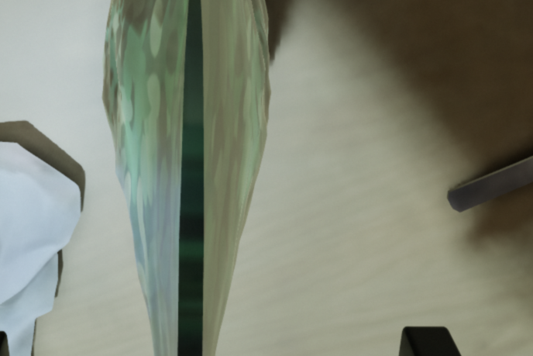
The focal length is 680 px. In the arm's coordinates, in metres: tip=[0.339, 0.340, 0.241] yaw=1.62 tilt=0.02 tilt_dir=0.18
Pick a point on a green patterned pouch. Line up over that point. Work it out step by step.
Green patterned pouch: pixel (169, 60)
Where the gripper would land: (190, 43)
Offset right in the picture: about -0.006 m
Offset up in the picture: about 0.040 m, after correcting for the viewing angle (in raw pixels, the point is below the landing spot)
Picture right, in the arm's axes = (cos(yaw), sin(yaw)) = (cos(1.62), sin(1.62)) = (-0.049, 0.999)
Picture up, in the arm's axes = (-sin(yaw), cos(yaw)) = (-0.999, -0.049)
Move = offset right * picture right + offset up * picture up = -0.006 * (-0.049, 0.999) + 0.040 * (-0.999, -0.049) = (-0.040, -0.008) m
Target = tip + move = (0.339, 0.340) + (-0.040, -0.008) = (0.299, 0.332) m
Distance to move = sqrt((-0.040)^2 + (-0.008)^2) = 0.041 m
Already lined up (within 0.02 m)? 0.041 >= 0.02, so no
